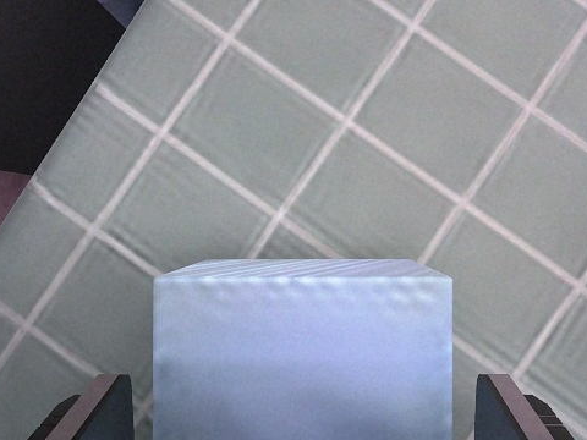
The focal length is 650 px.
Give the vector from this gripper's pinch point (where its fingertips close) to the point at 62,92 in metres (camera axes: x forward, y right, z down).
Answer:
(0.328, -0.176, -0.142)

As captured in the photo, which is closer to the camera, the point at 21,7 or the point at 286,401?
the point at 286,401

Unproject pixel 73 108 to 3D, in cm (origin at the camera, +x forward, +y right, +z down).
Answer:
(52.7, -17.6, -9.0)

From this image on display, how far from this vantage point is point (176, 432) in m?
0.150

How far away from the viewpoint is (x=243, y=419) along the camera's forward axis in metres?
0.149

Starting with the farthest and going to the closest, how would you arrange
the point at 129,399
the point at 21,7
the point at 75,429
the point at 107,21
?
the point at 107,21, the point at 21,7, the point at 129,399, the point at 75,429

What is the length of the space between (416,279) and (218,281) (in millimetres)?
45

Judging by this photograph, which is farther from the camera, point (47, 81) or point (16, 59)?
point (47, 81)

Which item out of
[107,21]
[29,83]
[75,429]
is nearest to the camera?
[75,429]

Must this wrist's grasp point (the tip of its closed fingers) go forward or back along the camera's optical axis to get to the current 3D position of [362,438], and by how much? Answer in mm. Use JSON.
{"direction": "back", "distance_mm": 18}

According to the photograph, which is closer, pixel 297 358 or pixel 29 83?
pixel 297 358

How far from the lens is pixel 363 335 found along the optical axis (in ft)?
0.485

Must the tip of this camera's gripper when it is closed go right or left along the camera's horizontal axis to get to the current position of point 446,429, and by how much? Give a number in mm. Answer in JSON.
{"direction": "right", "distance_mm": 32}

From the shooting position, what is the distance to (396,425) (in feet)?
0.484

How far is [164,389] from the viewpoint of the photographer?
0.150 metres

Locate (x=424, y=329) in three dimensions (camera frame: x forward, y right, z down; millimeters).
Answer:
(147, 30, 25)

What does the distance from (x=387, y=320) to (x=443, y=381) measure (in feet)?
0.062

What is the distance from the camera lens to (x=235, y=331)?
0.489 ft

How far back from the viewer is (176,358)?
0.150 meters

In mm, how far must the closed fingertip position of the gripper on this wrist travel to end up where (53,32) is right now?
356

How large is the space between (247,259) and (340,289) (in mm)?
72

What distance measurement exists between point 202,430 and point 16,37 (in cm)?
33.2

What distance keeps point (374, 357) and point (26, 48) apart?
0.356 meters

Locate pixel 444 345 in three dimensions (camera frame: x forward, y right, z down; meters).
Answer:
(0.147, 0.035, 0.029)

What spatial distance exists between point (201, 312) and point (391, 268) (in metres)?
0.054

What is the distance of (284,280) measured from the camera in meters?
0.149

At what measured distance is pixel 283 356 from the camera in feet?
0.487
